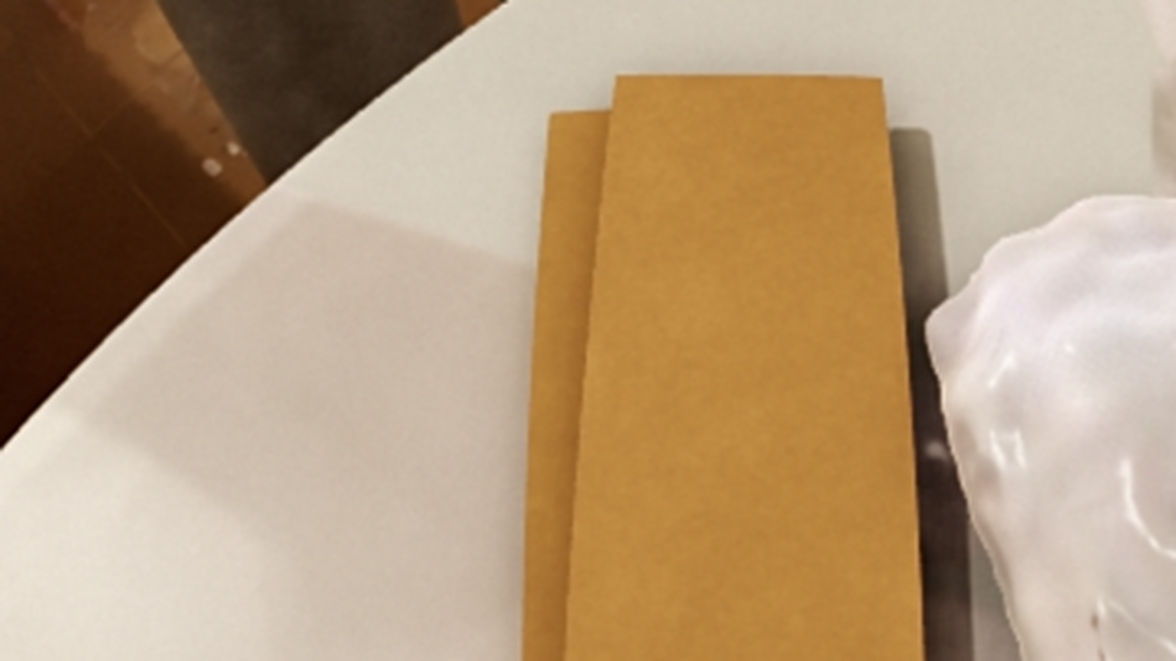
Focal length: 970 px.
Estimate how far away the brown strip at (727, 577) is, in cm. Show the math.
True size ≈ 6.4 cm
Endpoints: (570, 575), (921, 581)
Apparent size = √((921 - 570)² + (581 - 575)²) = 351 px
Distance from the camera = focal length · true size / apparent size = 970 · 6.4 / 351 = 17.7 cm
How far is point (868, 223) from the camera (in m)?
0.20
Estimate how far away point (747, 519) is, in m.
0.18
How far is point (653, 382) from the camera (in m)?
0.19
